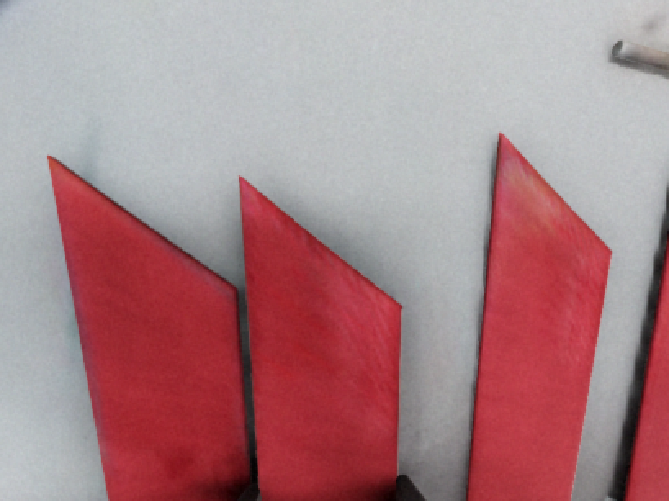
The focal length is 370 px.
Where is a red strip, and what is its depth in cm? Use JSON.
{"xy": [331, 431], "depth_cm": 8.6}
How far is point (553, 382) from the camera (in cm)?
10.0
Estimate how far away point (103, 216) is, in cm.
7.5
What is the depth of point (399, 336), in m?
0.084
